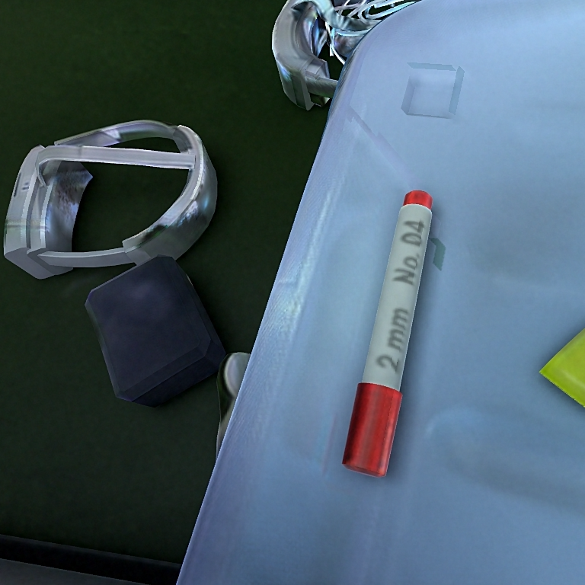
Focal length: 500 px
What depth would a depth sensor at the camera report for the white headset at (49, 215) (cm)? 67.4 cm.
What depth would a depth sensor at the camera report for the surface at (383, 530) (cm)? 21.3 cm.
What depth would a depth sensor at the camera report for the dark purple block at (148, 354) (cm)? 55.3 cm.
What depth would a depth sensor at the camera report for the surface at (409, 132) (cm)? 29.0 cm.
